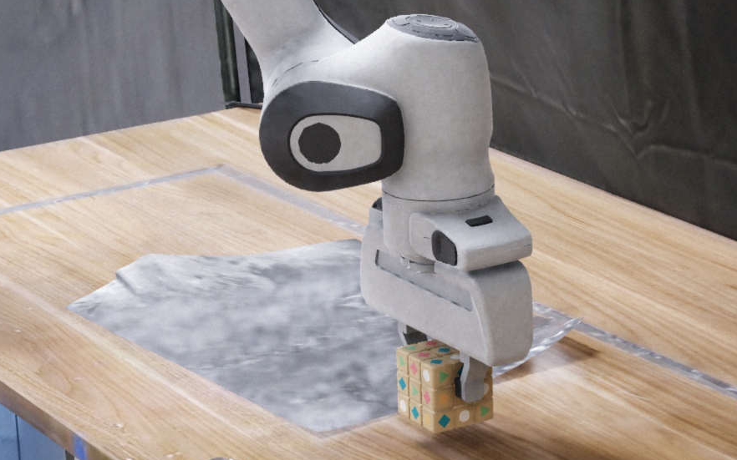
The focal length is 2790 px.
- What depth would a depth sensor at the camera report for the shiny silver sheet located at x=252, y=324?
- Approximately 2.52m
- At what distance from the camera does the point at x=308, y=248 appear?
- Approximately 2.69m
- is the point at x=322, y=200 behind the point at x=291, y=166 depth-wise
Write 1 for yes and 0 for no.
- 1
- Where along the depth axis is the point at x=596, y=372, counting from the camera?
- Approximately 2.37m
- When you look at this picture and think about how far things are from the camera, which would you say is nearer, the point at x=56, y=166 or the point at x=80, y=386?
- The point at x=80, y=386
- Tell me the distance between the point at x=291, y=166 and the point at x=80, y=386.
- Approximately 0.38m
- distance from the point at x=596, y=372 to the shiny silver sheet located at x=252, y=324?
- Approximately 0.34m
